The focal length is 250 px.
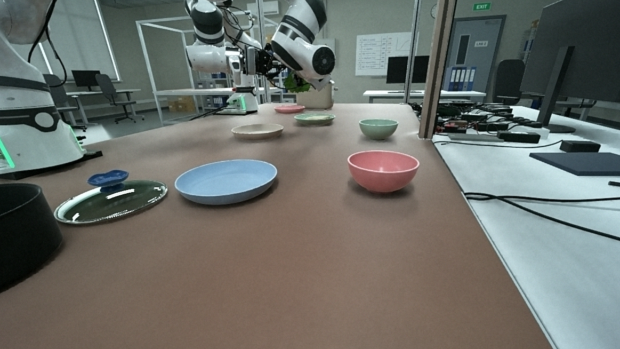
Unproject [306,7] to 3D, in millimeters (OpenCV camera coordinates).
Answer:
(-7, -421, 646)

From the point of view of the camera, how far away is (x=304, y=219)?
15.87 inches

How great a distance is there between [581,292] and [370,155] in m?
0.369

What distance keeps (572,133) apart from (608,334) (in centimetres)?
106.0

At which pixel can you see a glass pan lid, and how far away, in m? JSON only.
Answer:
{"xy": [99, 207], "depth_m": 0.419}

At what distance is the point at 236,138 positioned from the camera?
962 mm

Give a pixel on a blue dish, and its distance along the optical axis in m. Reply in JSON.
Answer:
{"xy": [227, 187], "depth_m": 0.521}

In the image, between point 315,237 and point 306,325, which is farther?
point 315,237

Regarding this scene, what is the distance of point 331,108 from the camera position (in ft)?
5.898

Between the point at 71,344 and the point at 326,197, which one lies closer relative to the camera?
the point at 71,344

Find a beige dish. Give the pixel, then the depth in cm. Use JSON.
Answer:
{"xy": [256, 129], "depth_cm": 106.4}

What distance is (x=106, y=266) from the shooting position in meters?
0.313

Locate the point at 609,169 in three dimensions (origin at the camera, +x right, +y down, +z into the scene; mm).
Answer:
(678, -11, 557)

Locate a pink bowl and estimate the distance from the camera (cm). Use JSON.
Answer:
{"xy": [401, 167], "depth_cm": 52.2}

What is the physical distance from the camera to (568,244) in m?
0.337

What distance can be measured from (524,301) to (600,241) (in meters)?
0.212

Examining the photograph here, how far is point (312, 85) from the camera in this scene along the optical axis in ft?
2.761

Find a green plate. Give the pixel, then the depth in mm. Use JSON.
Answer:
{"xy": [314, 121], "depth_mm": 1145}

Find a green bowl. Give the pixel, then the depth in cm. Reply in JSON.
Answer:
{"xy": [371, 126], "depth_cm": 83.4}

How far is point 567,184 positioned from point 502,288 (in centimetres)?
42.8

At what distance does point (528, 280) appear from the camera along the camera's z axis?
0.913ft

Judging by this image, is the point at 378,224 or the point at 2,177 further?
the point at 2,177

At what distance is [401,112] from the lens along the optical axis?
1500 millimetres
